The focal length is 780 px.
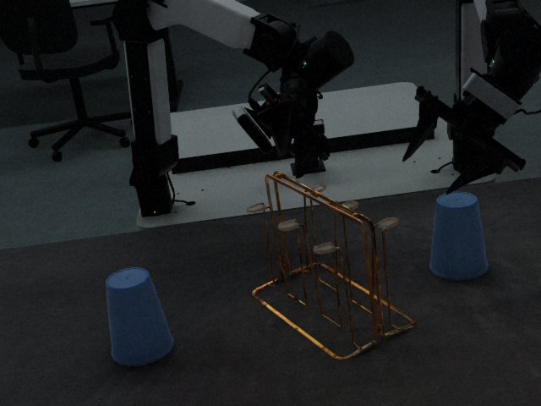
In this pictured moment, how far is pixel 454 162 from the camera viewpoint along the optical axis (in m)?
1.48

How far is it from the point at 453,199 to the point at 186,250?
0.45 m

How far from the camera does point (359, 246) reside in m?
1.24

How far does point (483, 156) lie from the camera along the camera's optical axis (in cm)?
100.5

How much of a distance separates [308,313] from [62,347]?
34.0cm

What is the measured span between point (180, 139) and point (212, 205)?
1.082 feet

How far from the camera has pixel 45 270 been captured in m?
1.30

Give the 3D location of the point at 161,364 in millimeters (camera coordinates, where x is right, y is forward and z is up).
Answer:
(-140, 1006, -207)

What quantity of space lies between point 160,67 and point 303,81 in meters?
0.29

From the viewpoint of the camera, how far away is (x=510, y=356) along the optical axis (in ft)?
3.06

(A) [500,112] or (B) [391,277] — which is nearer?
(A) [500,112]

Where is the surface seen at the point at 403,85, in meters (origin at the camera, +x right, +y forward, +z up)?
(0.347, 2.036, 0.305)

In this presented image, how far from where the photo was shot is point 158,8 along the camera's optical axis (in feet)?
4.11

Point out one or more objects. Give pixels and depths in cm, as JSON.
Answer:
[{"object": "blue cup", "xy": [131, 303], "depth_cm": 98.4}, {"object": "gold wire cup rack", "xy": [327, 248], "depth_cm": 93.7}]

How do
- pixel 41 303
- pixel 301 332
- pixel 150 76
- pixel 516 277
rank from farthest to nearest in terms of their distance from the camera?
pixel 150 76 > pixel 41 303 > pixel 516 277 > pixel 301 332

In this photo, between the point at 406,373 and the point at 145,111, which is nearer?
the point at 406,373

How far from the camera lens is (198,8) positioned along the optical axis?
3.992ft

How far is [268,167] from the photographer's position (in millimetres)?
1608
